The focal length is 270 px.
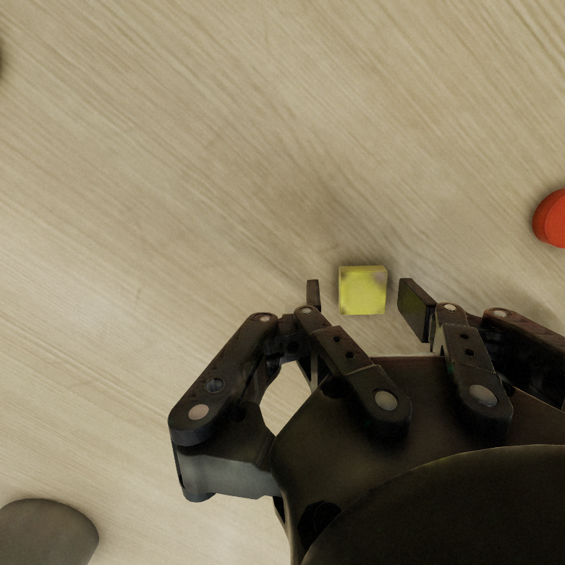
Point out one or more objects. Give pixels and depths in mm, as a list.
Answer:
- red circle (562,216): 139 mm

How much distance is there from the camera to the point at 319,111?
0.14m

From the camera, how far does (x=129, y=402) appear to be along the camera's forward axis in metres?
0.23

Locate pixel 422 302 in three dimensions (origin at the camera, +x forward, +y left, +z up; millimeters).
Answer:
(129, -71, -8)

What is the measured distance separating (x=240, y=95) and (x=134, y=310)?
0.16 meters

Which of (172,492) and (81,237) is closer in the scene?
(81,237)

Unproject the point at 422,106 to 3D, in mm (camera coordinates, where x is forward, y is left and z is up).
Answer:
(131, -79, 99)

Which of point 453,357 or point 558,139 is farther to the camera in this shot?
point 558,139

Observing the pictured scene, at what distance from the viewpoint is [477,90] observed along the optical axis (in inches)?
4.95

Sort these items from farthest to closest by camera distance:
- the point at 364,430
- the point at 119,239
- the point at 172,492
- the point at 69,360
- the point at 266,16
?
the point at 172,492 → the point at 69,360 → the point at 119,239 → the point at 266,16 → the point at 364,430

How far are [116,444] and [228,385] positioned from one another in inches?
9.02

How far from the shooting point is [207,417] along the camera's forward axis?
75 millimetres

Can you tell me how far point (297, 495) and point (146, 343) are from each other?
0.593 feet

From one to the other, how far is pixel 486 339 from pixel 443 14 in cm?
16.1

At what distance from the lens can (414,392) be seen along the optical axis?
7.9 cm

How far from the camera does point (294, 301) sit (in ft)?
0.61

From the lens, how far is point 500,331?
0.11m

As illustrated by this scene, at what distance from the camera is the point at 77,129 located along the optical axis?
0.15 metres
